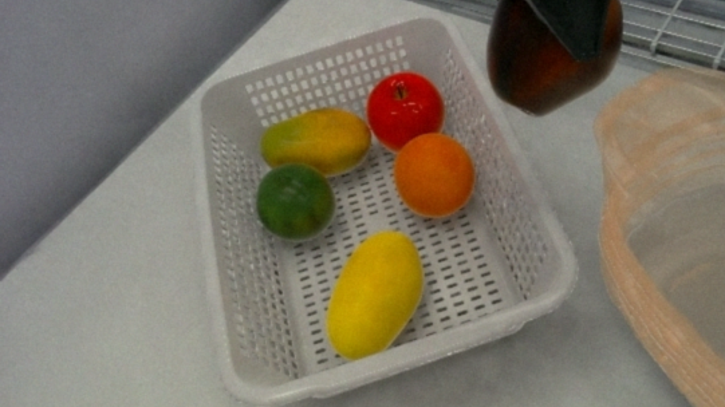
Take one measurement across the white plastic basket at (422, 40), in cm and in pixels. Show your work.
True span ≈ 27.1 cm
Edges: (202, 259), (524, 148)
Apparent span = sqrt((524 - 202)^2 + (259 - 148)^2) = 341 px
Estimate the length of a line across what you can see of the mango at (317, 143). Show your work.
True span ≈ 10.8 cm
Edges: (259, 143), (371, 143)
Apparent span = 371 - 259 = 112 px
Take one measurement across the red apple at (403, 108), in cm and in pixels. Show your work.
True span ≈ 7.7 cm
Edges: (369, 125), (440, 92)
Apparent span = sqrt((440 - 369)^2 + (125 - 92)^2) = 78 px
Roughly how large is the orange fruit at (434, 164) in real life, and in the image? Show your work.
True span ≈ 7.6 cm
Edges: (434, 134), (434, 217)
Apparent span = 217 - 134 = 83 px
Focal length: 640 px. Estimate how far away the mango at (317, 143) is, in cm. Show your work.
Depth = focal length * true span / apparent span = 640 * 10.8 / 112 = 61.7 cm
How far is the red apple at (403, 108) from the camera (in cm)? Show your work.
Depth = focal length * true span / apparent span = 640 * 7.7 / 78 = 63.2 cm
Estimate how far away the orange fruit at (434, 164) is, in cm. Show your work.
Depth = focal length * true span / apparent span = 640 * 7.6 / 83 = 58.6 cm
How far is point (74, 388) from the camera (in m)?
0.58
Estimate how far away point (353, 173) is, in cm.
65.9
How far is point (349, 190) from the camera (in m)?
0.65
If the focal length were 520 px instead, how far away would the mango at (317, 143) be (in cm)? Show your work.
Depth = focal length * true span / apparent span = 520 * 10.8 / 112 = 50.1 cm
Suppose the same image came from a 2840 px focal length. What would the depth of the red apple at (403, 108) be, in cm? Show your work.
Depth = focal length * true span / apparent span = 2840 * 7.7 / 78 = 280.4 cm
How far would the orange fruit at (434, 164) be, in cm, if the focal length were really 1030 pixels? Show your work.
Depth = focal length * true span / apparent span = 1030 * 7.6 / 83 = 94.3 cm
